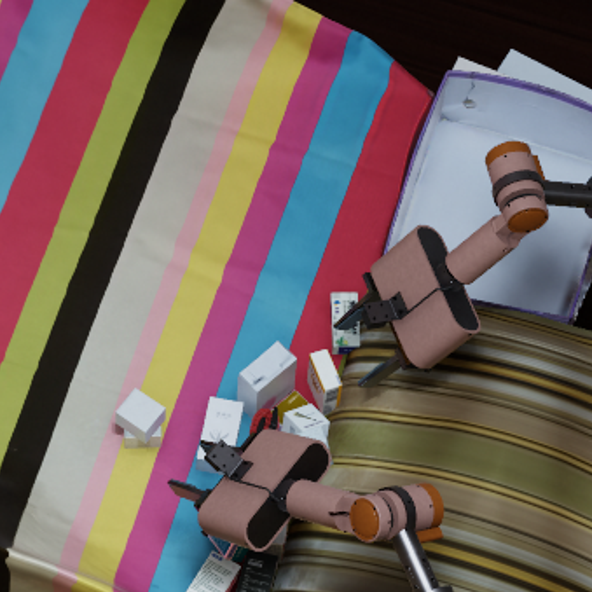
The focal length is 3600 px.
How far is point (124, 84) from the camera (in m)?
4.491
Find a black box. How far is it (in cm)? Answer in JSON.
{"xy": [262, 577], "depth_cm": 417.2}
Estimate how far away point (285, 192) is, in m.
4.439
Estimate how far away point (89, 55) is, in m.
4.488
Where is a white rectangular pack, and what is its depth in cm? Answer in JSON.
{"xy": [329, 393], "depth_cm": 425.3}
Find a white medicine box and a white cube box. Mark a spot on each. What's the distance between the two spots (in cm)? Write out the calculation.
White medicine box: pixel (213, 573), depth ≈ 416.8 cm
White cube box: pixel (130, 418), depth ≈ 422.7 cm
Difference in the image plane ≈ 20.4 cm
Depth difference = 422.7 − 416.8 = 5.9 cm
Distance = √(difference in the image plane² + depth difference²) = √(20.4² + 5.9²) = 21.2 cm
